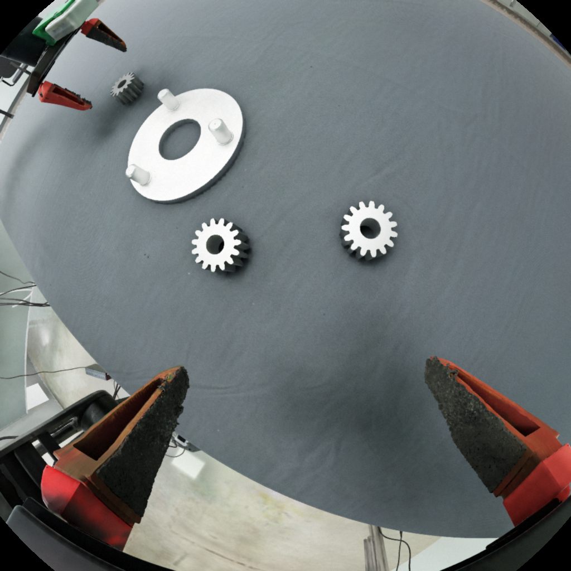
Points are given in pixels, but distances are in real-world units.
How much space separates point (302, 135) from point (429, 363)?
0.678ft

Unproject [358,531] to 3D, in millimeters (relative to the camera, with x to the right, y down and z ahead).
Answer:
(488, 1633, 1063)

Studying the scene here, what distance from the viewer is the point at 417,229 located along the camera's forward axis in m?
0.190

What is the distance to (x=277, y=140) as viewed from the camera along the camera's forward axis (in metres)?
0.205

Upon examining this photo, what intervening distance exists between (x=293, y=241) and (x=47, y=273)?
1.179 ft

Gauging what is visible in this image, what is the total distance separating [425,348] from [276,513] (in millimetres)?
1686

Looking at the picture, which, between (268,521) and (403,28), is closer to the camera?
(403,28)

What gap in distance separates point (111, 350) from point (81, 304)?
74 mm

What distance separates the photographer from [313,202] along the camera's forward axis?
201 mm

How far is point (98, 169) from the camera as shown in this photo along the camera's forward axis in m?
0.236

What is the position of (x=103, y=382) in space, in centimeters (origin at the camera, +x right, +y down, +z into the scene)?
(-120.3, 63.9, 128.4)

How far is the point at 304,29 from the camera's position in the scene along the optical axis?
19.8 cm

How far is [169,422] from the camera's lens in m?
0.072

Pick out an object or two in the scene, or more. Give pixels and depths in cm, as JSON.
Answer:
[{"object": "steel gear", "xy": [233, 238], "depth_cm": 18.5}, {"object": "silver carrier plate", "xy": [149, 177], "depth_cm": 21.3}]

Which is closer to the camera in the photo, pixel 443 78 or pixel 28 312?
pixel 443 78

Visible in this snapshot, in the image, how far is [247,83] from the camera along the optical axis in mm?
208

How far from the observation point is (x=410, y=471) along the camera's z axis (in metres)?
0.190

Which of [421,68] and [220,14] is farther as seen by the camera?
[220,14]
